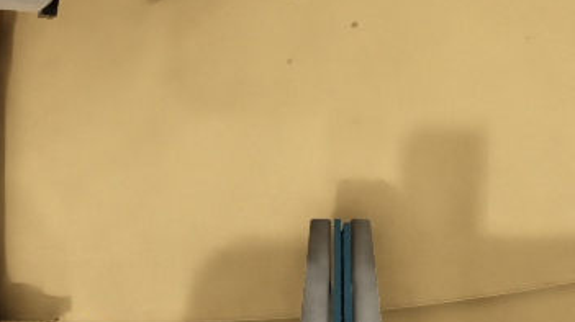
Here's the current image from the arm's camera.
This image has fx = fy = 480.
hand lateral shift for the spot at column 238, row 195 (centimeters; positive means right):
-3.7
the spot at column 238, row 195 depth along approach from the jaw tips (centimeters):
2.8
